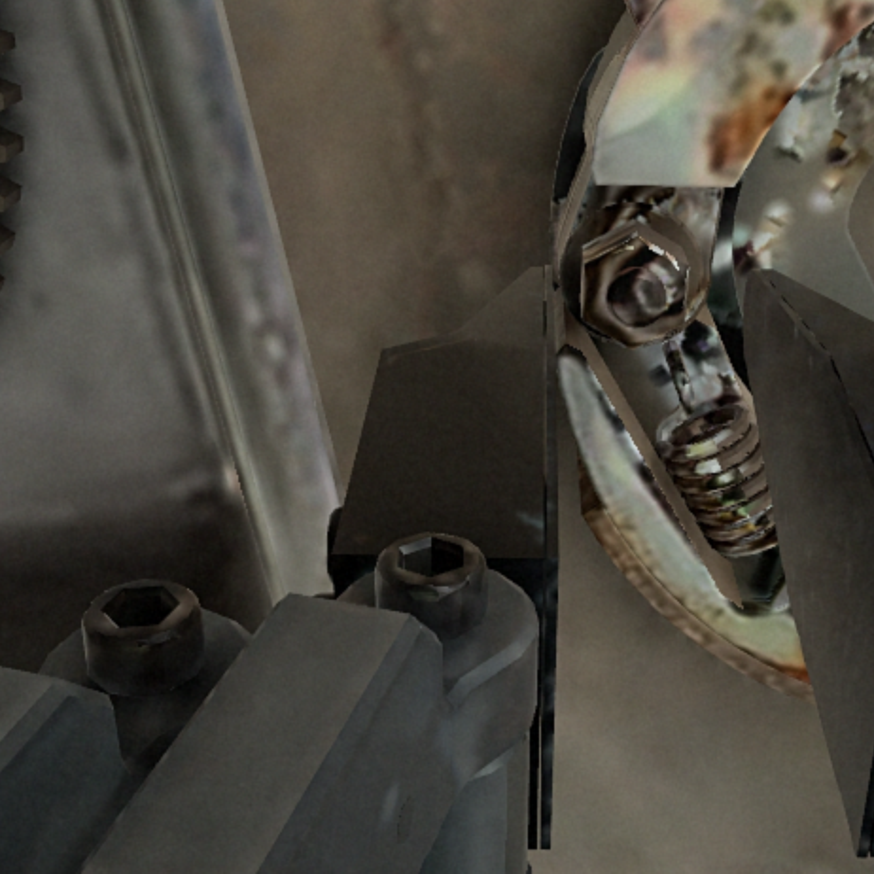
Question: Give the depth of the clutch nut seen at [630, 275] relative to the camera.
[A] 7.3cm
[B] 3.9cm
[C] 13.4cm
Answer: C

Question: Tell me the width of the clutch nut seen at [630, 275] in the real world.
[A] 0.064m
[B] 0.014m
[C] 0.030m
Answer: B

